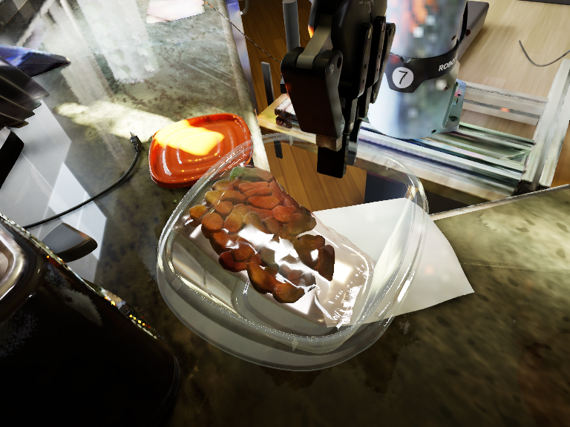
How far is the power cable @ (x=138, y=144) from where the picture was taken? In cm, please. ~55.2 centimeters
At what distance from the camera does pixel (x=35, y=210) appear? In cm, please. ~49.3 centimeters
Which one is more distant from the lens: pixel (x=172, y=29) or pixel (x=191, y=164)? pixel (x=172, y=29)
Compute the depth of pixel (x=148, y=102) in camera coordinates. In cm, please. ~65.9 centimeters
